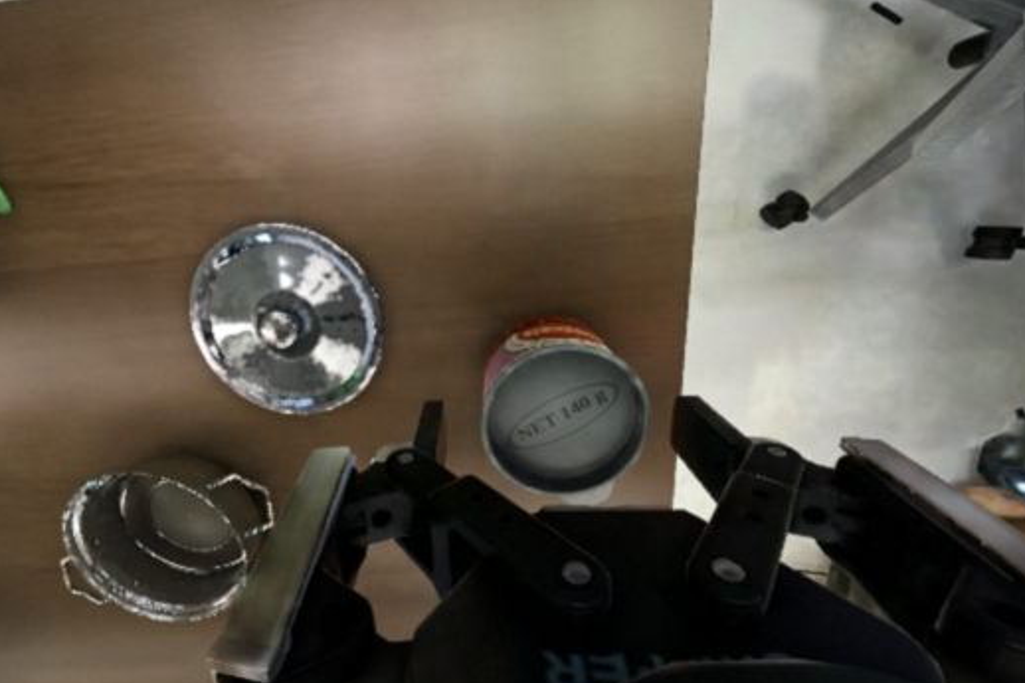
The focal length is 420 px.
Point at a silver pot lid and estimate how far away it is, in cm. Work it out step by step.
Pixel: (309, 349)
Endpoints: (189, 317), (383, 317)
Apparent span = 383 − 189 = 194 px
Actual span ≈ 9.8 cm
Depth = focal length × actual span ÷ apparent span = 420 × 9.8 ÷ 194 = 21.2 cm
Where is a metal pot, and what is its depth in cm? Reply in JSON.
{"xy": [192, 547], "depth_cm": 26.3}
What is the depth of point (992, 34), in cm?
62.9
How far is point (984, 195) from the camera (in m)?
0.804
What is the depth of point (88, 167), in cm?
19.6
